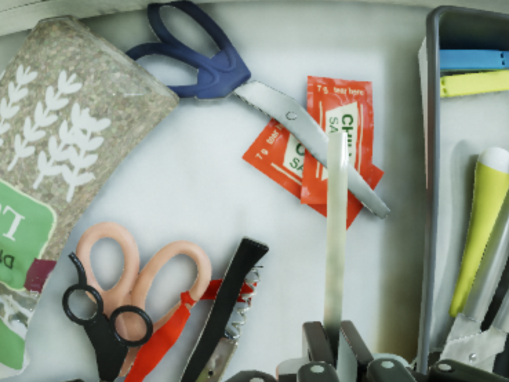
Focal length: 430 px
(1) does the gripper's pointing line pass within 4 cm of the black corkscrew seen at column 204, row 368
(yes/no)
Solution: no
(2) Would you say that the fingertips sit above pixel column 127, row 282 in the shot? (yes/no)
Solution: no
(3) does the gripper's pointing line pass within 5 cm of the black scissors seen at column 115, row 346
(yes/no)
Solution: no
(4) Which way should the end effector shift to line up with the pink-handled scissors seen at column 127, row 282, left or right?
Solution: left
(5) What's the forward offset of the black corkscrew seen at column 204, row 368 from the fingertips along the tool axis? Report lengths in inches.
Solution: around 3.2 in
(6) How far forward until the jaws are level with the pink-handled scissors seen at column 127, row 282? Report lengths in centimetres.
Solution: around 9.0 cm
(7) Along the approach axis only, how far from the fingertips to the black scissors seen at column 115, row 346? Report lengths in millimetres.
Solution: around 84 mm
